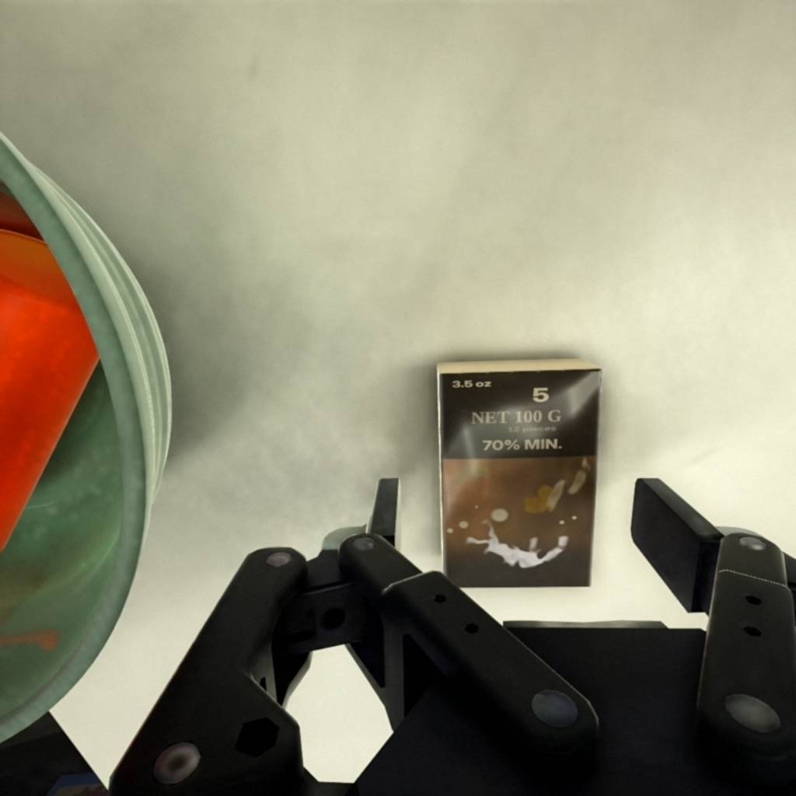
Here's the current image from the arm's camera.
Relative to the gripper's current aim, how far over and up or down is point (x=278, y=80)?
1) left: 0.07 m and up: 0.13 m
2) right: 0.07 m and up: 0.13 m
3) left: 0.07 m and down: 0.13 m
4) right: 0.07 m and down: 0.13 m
1)
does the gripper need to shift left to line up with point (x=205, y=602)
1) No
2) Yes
2)
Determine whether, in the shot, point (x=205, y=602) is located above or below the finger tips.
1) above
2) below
2)
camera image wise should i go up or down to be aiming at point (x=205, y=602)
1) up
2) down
2)
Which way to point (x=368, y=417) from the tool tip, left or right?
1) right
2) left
2)
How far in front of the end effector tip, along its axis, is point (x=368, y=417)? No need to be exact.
0.02 m
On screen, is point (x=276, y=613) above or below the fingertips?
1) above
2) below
2)
